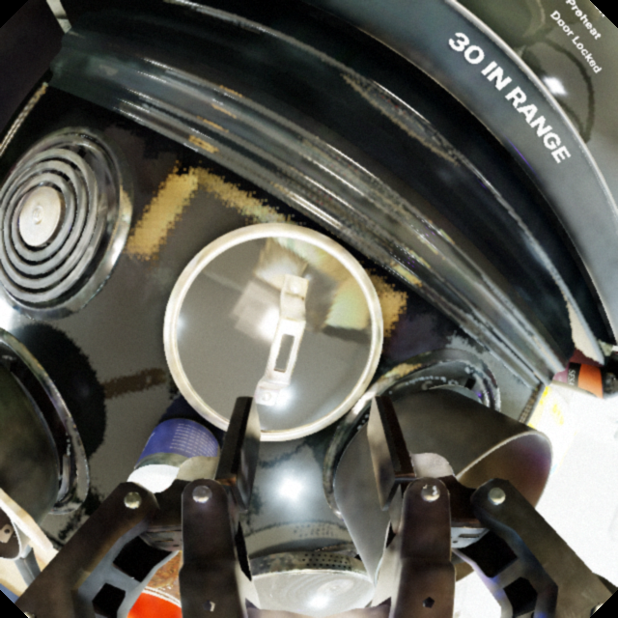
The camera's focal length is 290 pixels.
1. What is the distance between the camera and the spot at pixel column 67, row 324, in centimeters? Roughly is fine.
19 centimeters
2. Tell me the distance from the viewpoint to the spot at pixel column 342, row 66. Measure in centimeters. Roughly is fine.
13 centimeters
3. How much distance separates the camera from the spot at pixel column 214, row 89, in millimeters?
172 millimeters
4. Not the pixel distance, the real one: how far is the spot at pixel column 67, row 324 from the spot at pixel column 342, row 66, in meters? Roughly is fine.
0.28 meters
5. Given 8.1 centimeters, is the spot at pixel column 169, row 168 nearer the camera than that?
no
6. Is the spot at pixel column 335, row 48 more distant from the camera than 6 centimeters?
yes
